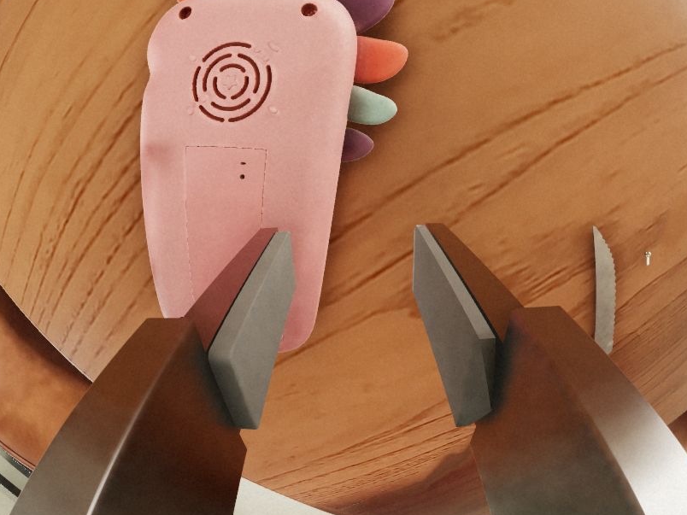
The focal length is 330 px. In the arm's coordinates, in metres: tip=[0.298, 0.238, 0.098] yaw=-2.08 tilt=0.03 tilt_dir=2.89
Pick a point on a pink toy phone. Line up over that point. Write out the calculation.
Pink toy phone: pixel (230, 59)
Going straight down, the gripper lands at: (350, 201)
Error right in the image ≈ -0.032 m
Error up in the image ≈ 0.051 m
Image right, in the arm's axes = (cos(yaw), sin(yaw)) = (cos(-2.08), sin(-2.08)) = (-0.487, -0.873)
Image up, in the arm's axes = (-sin(yaw), cos(yaw)) = (0.873, -0.487)
Move = error right · image right + error up · image up = -0.032 · (-0.487, -0.873) + 0.051 · (0.873, -0.487) = (0.060, 0.003) m
Target = tip + move = (0.298, 0.238) + (0.060, 0.003) = (0.358, 0.241) m
Length of the move = √(0.060² + 0.003²) = 0.060 m
Lined up before moving (within 0.02 m)? 0.060 ≥ 0.02, so no
